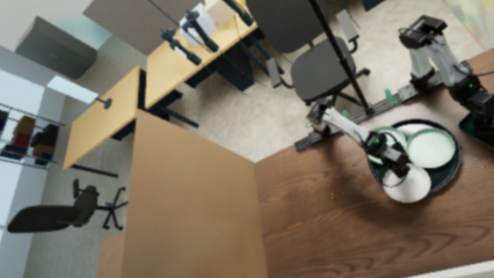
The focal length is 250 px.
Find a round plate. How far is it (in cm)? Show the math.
Pixel: (428, 154)
Opposite edges: (430, 127), (430, 167)
Apparent span = 167 − 127 = 40 px
Actual span ≈ 18.2 cm
Depth = focal length × actual span ÷ apparent span = 250 × 18.2 ÷ 40 = 113.8 cm
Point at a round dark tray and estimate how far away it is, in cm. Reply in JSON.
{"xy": [441, 181], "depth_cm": 105.7}
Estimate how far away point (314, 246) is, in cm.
125.7
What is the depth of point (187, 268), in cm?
94.4
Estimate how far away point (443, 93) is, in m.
1.157
